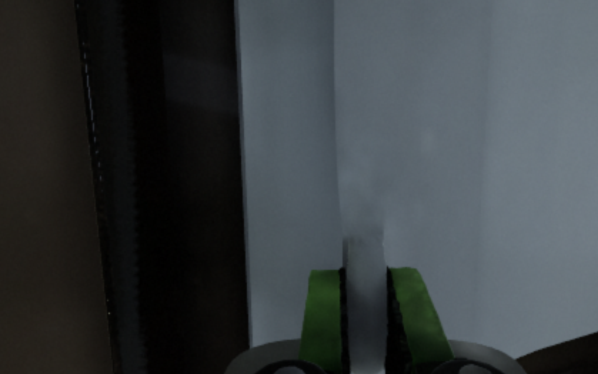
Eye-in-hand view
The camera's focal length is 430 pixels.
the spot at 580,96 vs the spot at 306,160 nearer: the spot at 306,160
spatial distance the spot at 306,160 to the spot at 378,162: 39 millimeters
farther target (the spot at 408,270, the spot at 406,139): the spot at 406,139
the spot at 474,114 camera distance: 152 millimeters
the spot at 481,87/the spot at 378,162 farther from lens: the spot at 481,87
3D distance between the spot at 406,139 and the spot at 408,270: 45 millimeters
